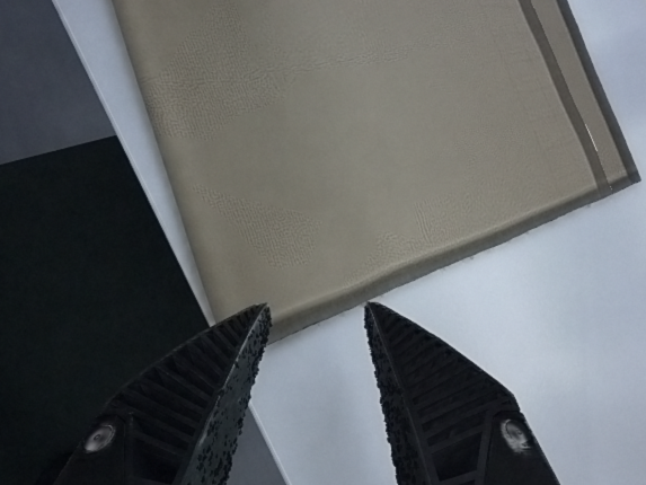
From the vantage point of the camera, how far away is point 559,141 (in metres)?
0.26

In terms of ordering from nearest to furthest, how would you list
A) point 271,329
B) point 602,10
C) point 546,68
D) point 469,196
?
point 271,329 → point 469,196 → point 546,68 → point 602,10

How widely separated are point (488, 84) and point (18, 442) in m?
0.82

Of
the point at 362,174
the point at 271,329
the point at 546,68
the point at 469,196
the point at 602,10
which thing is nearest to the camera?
the point at 271,329

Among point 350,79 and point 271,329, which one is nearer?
point 271,329

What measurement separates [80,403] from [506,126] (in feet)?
2.43

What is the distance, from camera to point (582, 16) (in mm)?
304

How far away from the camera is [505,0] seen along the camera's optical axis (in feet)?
0.88

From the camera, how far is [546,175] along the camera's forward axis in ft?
0.83

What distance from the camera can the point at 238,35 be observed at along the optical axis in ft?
0.65

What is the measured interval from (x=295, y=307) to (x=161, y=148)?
12.3 cm

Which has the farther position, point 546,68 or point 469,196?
point 546,68

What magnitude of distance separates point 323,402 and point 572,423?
207 mm

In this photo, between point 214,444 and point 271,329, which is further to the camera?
point 271,329

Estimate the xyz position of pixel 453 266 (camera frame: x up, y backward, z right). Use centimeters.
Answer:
(-1.8, -22.5, 10.0)

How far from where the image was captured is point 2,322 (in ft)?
1.70

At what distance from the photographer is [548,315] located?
0.24m

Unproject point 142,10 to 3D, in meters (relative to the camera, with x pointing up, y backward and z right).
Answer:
(0.143, -0.180, -0.111)

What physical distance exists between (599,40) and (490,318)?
13.26 inches

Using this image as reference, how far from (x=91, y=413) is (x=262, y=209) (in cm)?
59.0

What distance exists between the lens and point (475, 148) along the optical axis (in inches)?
9.39

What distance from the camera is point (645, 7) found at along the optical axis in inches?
13.31

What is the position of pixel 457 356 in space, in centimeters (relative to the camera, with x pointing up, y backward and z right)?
(-3.2, -8.5, 3.8)
